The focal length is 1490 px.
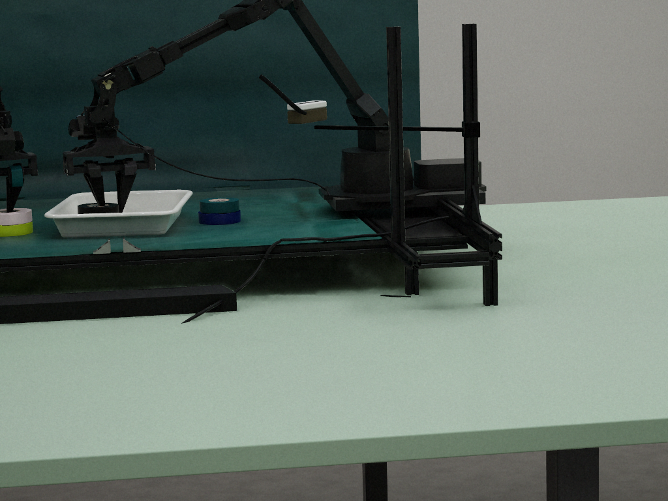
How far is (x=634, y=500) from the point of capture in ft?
11.788

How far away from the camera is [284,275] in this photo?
2611mm

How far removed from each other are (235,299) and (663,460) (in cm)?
191.8

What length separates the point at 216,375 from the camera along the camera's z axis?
1.936 m

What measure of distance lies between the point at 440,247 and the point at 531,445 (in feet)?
2.535

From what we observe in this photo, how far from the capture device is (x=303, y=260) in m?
2.752

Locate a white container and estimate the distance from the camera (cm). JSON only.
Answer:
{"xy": [160, 212], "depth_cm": 248.5}

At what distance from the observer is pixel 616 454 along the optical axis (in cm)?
394.7

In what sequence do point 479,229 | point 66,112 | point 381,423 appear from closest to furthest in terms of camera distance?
point 381,423, point 479,229, point 66,112

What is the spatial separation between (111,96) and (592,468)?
115.2cm

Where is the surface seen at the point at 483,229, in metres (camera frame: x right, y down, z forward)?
(0.230, -0.032, 2.300)

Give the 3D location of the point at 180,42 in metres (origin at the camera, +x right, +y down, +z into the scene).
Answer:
(-0.262, -0.354, 2.540)

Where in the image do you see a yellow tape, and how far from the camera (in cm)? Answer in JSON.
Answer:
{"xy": [8, 232], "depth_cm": 255.5}

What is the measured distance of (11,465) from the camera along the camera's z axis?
1601 mm

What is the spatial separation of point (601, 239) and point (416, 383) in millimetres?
1120

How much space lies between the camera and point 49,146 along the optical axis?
3.015 m

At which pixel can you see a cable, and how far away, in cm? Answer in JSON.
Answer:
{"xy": [294, 239], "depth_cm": 239.0}

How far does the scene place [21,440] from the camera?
167.6cm

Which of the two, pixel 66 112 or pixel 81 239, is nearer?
pixel 81 239

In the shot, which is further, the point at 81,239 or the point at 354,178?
the point at 354,178

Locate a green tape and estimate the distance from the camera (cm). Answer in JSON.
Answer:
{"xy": [225, 202], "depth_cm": 261.4}
